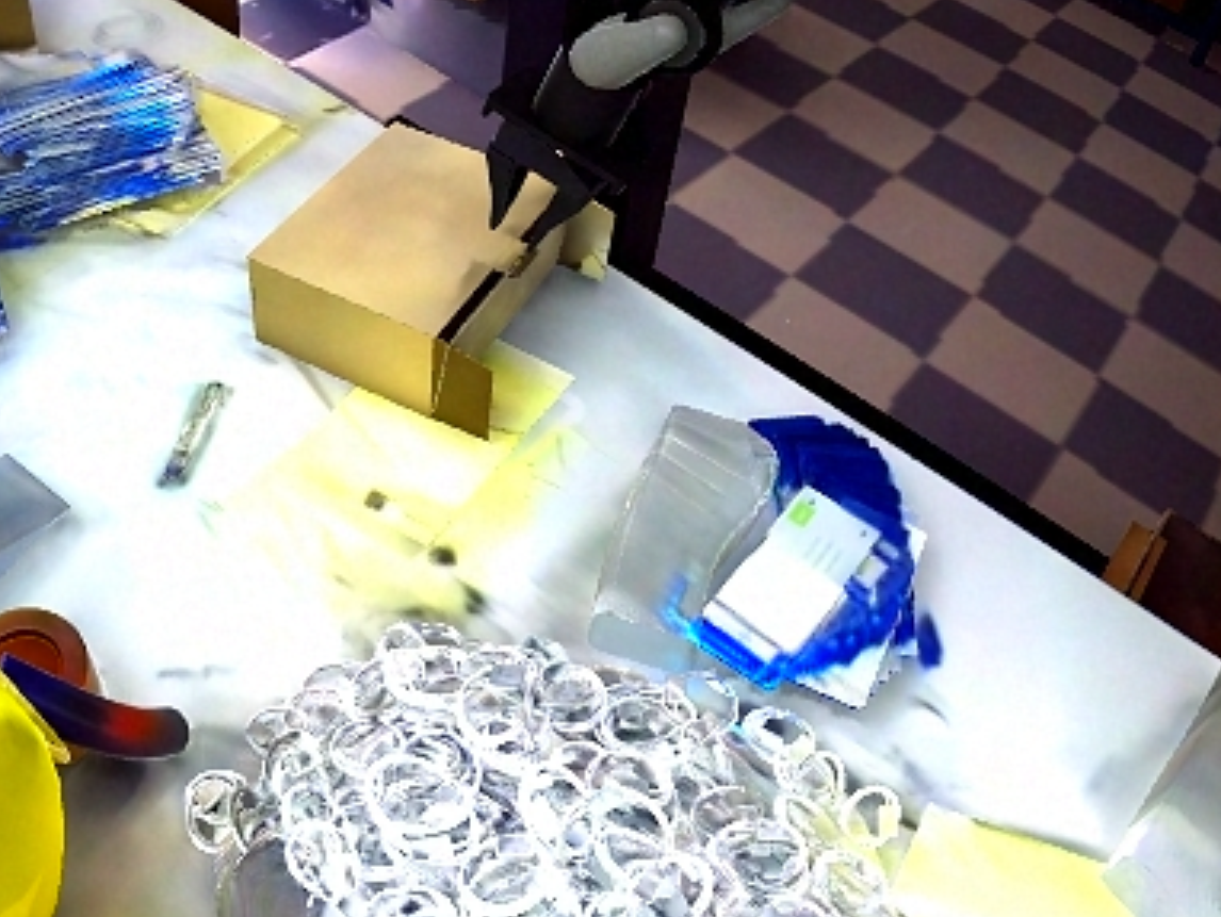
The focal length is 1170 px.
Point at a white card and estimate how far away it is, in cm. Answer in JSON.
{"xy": [829, 547], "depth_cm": 80.1}
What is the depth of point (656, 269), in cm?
211.0
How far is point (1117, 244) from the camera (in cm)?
241.7
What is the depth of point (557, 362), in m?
0.932
